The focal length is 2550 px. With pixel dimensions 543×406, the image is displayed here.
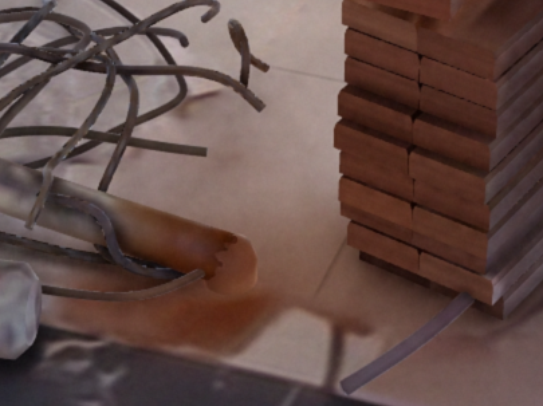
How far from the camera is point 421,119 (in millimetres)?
1497

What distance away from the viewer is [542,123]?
1.53 metres

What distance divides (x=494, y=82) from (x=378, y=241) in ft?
0.50

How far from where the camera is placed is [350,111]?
5.002 ft

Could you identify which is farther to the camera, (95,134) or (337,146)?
(95,134)

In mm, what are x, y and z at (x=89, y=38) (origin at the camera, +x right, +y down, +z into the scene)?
(-125, -113, 1751)

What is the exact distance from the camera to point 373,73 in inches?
59.48

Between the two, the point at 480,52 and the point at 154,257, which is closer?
the point at 480,52

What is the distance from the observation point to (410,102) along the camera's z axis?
1506 millimetres

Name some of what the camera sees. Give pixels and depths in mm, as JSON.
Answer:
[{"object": "bent brown rod", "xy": [235, 24], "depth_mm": 1688}]

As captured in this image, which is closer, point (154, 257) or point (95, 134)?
point (154, 257)

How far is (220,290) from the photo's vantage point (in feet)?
5.13

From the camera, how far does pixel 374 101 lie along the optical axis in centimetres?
151.2

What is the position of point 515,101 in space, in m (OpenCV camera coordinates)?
(0.142, -0.059, 1.487)

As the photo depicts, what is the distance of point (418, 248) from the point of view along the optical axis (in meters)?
1.55

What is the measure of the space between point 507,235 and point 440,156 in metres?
0.07

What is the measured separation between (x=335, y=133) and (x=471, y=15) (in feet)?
0.37

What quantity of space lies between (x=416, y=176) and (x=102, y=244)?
0.677ft
